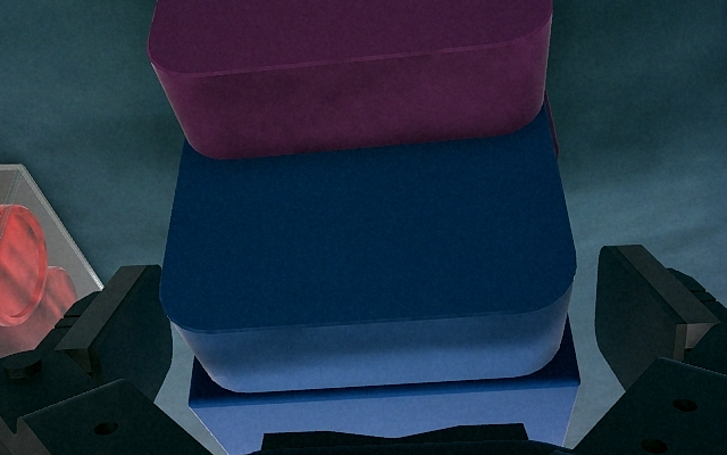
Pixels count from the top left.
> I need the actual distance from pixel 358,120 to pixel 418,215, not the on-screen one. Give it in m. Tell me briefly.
0.017 m
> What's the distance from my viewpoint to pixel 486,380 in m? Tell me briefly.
Close to 0.118 m.
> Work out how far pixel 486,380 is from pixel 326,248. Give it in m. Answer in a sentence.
I get 0.033 m.
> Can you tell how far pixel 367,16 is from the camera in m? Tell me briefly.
Maybe 0.110 m.
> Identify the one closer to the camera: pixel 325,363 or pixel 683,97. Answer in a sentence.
Pixel 325,363 is closer to the camera.
